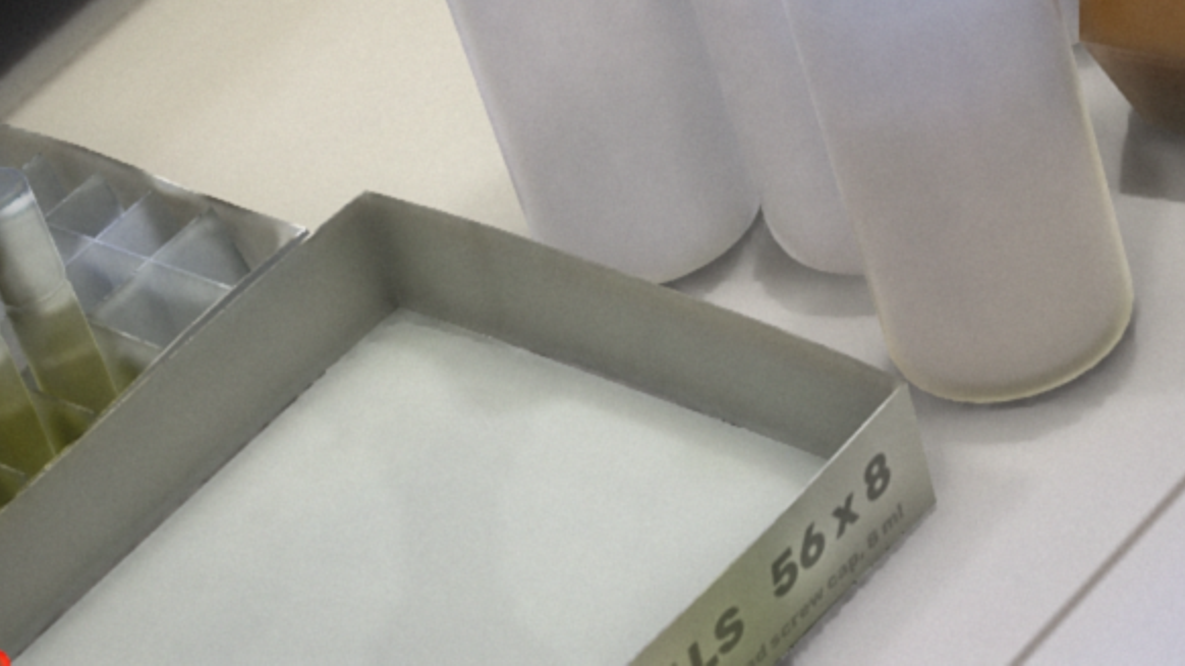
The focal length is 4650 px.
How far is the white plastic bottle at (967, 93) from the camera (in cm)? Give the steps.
Physical span ≈ 5.1 cm
Endpoints: (822, 134), (1076, 64)
Apparent span = sqrt((1076 - 822)^2 + (134 - 64)^2) = 263 px
Distance from the camera = focal length * physical span / apparent span = 4650 * 5.1 / 263 = 90.2 cm
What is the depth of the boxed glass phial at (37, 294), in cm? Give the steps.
Physical span ≈ 1.4 cm
Endpoints: (4, 309), (68, 281)
Apparent span = sqrt((68 - 4)^2 + (309 - 281)^2) = 70 px
Distance from the camera = focal length * physical span / apparent span = 4650 * 1.4 / 70 = 93.0 cm
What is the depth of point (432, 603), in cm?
92.2
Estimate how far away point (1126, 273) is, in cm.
93.2
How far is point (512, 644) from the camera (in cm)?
90.6
